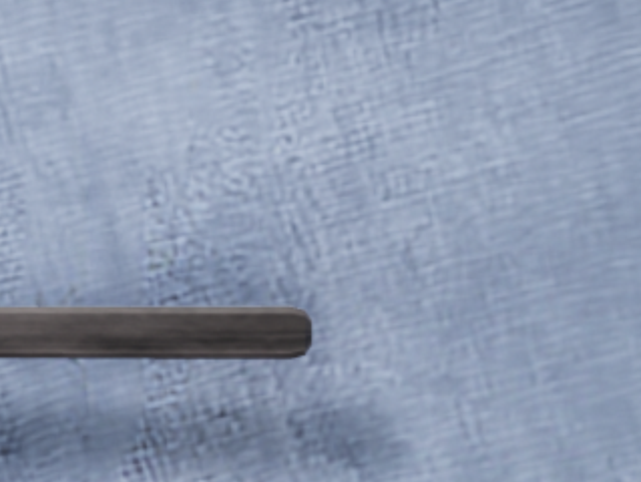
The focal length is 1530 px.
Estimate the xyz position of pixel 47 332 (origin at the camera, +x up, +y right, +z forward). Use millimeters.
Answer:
(-11, -33, 181)

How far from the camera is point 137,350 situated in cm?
18.1

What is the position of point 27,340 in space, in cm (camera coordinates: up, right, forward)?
(-1.2, -3.5, 18.1)

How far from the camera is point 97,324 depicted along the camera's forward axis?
0.181m

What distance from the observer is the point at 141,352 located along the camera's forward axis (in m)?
0.181

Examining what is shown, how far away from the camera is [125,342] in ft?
0.594

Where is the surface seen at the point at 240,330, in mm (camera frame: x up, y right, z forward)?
(-11, -10, 181)

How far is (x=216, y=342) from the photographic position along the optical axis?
0.594 ft

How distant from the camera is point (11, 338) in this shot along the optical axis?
7.15 inches

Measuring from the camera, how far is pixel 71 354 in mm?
182

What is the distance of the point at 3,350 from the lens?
182mm

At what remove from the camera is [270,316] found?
0.593 feet
